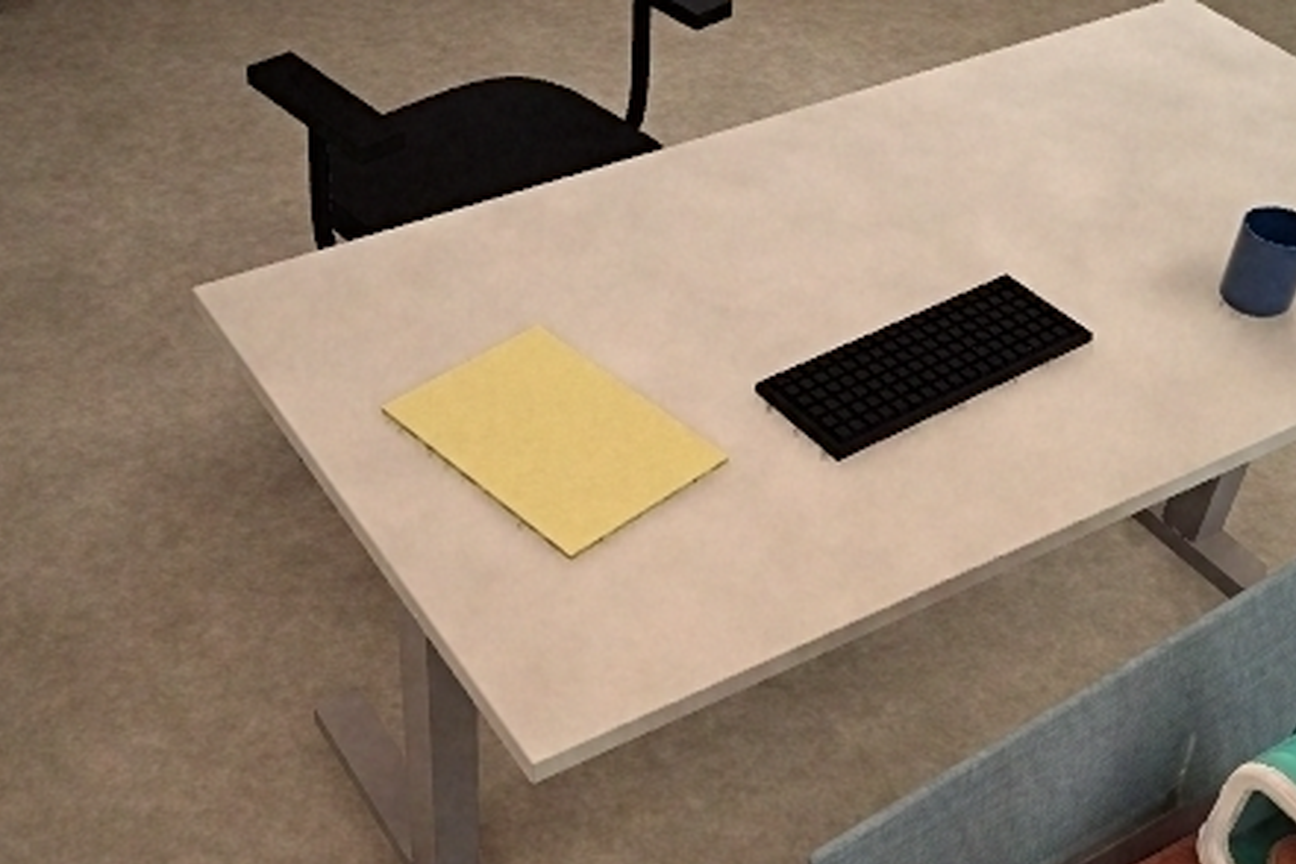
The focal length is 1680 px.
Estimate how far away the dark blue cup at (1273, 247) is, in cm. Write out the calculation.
True size ≈ 12.2 cm
Endpoints: (1249, 315), (1287, 208)
Size in the image = √((1287 - 1249)² + (315 - 208)²) = 114 px
Depth = focal length × true size / size in the image = 1680 × 12.2 / 114 = 179.8 cm
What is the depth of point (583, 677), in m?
1.437
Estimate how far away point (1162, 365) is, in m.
1.772
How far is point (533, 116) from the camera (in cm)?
257.5
